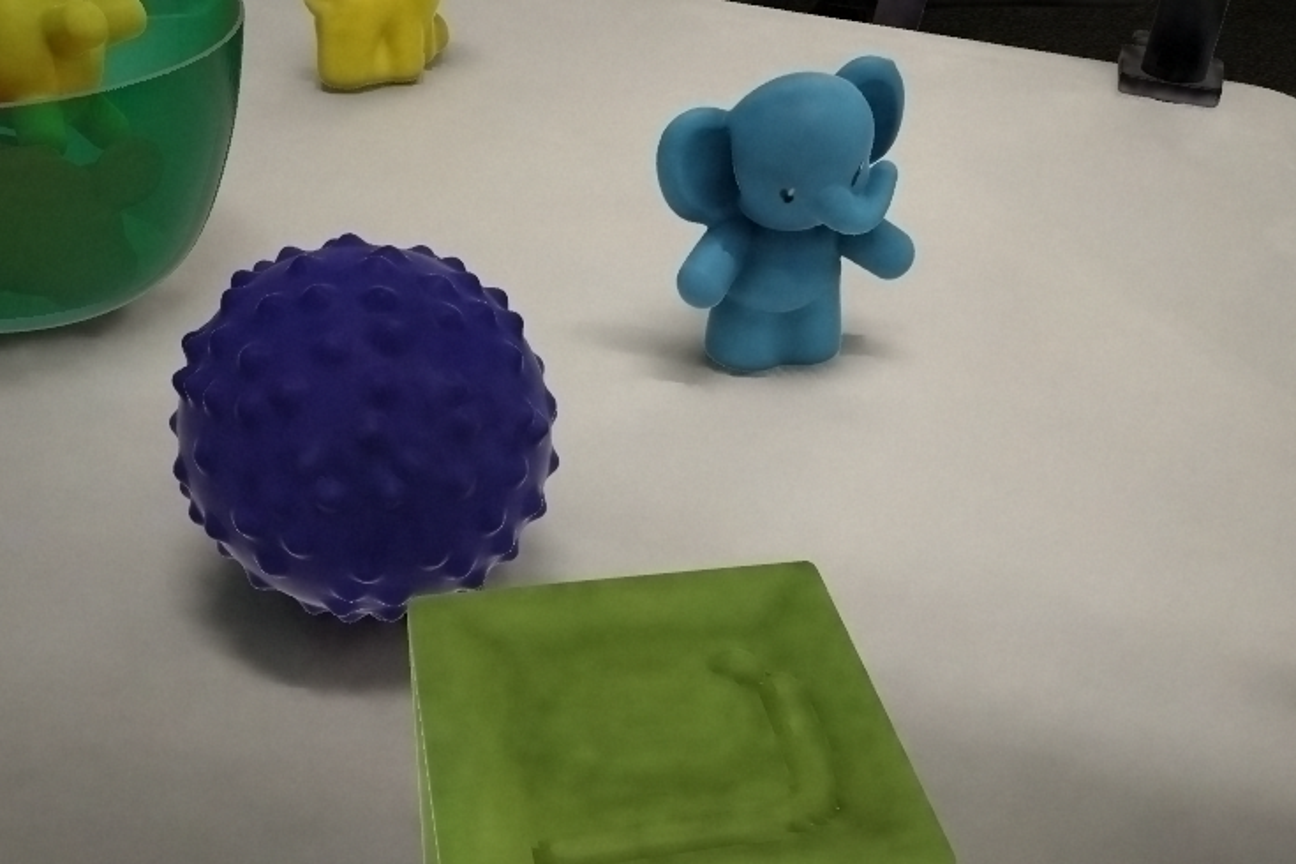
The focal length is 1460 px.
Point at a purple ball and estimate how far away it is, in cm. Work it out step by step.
Position in the image: (358, 496)
Edges: (181, 492), (540, 359)
Size in pixels = sqrt((540 - 181)^2 + (492 - 359)^2) = 383 px
Actual size ≈ 8.1 cm
Distance from the camera = focal length * actual size / size in pixels = 1460 * 8.1 / 383 = 30.9 cm
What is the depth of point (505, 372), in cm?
30.8
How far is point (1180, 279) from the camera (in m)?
0.520
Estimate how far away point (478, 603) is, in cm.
18.2
